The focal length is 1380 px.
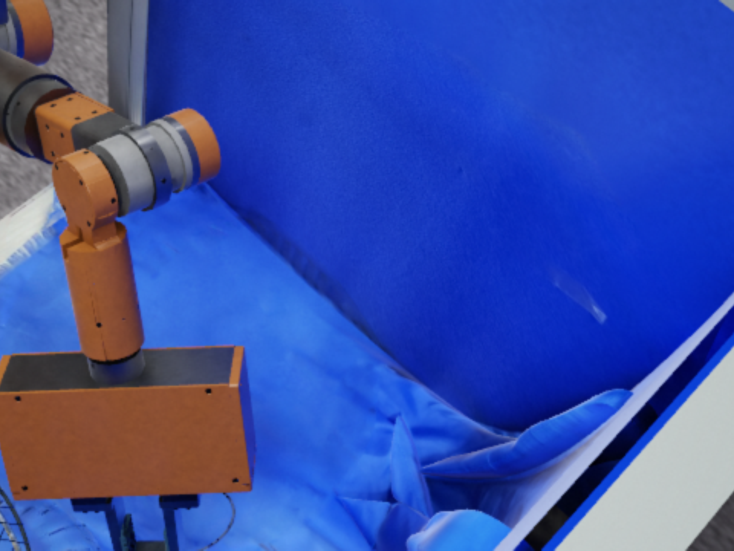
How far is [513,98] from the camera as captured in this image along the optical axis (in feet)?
2.854

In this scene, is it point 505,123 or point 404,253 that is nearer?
point 505,123

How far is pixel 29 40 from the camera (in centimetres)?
106.5

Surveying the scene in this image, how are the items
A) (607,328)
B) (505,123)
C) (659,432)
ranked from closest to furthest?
(659,432), (505,123), (607,328)

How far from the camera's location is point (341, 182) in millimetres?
1080

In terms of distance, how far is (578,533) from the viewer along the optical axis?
531 mm

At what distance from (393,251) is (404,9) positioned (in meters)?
0.251

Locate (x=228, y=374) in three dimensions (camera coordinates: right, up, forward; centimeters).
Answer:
(-8.7, -6.2, 86.7)

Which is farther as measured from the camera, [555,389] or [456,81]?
[555,389]

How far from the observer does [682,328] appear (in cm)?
89.4

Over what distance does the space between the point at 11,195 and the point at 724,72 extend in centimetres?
153.2

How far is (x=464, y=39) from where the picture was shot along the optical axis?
86.7 centimetres

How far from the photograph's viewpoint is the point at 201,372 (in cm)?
87.0

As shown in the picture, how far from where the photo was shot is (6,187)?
2089mm

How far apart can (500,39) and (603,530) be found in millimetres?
393

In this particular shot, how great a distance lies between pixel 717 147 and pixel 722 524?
133.7 cm

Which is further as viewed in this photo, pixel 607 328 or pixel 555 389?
pixel 555 389

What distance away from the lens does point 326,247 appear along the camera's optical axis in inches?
45.78

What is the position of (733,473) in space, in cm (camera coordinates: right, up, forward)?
(14.7, -7.9, 55.4)

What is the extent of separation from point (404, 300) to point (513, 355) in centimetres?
11.2

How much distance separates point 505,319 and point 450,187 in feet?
0.392

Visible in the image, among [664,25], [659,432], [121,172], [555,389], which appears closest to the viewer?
[659,432]

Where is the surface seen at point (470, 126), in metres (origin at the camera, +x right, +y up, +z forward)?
(0.069, 0.099, 0.919)
